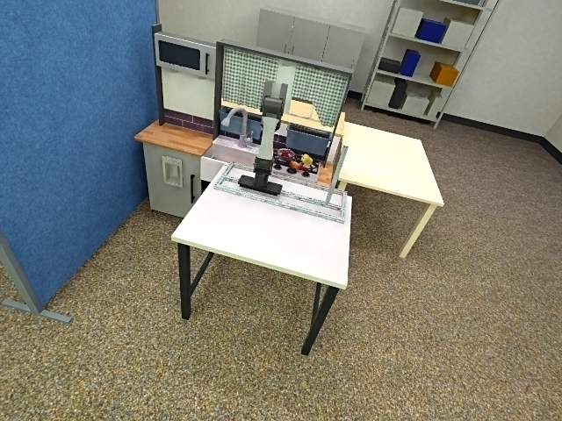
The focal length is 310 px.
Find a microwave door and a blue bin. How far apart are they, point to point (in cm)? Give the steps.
Microwave door: pixel (202, 65), depth ≈ 157.9 cm
Blue bin: pixel (316, 146), depth ≈ 176.1 cm
Difference in the image plane ≈ 70.7 cm
Depth difference = 176.1 - 157.9 = 18.2 cm
Total distance = sqrt(difference in the image plane^2 + depth difference^2) = sqrt(70.7^2 + 18.2^2) = 73.0 cm
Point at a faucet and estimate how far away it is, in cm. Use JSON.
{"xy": [230, 115], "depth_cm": 164.2}
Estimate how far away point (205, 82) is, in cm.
167.7
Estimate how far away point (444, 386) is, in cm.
146.6
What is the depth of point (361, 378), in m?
1.428
